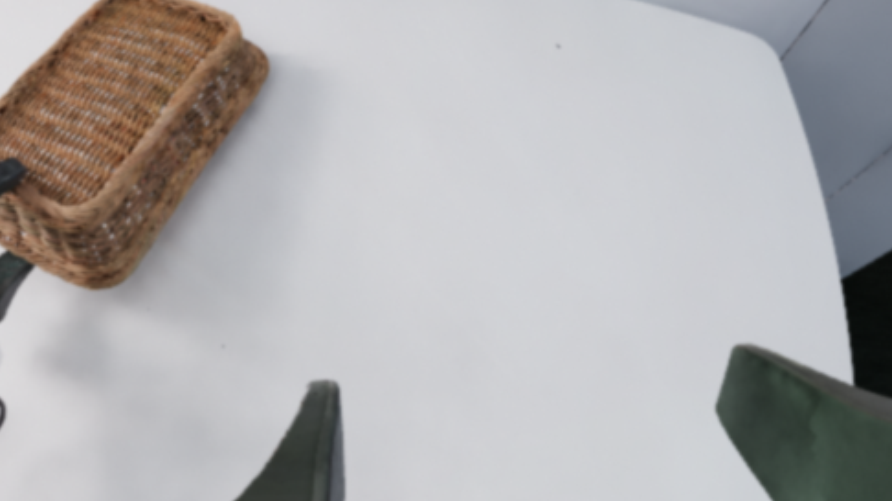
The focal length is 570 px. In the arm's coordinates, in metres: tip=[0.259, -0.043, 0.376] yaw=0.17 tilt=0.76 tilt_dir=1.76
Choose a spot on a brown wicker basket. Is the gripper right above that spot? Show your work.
Brown wicker basket: at (52, 222)
Spot straight below the gripper: (422, 459)
Offset right in the image ≈ -0.259 m
Offset up in the image ≈ 0.164 m
Image right, in the arm's axes = (cos(yaw), sin(yaw)) = (cos(0.17), sin(0.17)) = (0.986, 0.169)
Image up, in the arm's axes = (-sin(yaw), cos(yaw)) = (-0.169, 0.986)
Move = offset right × image right + offset up × image up = -0.259 × (0.986, 0.169) + 0.164 × (-0.169, 0.986) = (-0.283, 0.118) m
New position = tip + move = (0.259, -0.043) + (-0.283, 0.118) = (-0.024, 0.075) m
Length of the move = √((-0.283)² + 0.118²) = 0.307 m
Lined up (within 0.02 m)? 0.307 ≥ 0.02, so no
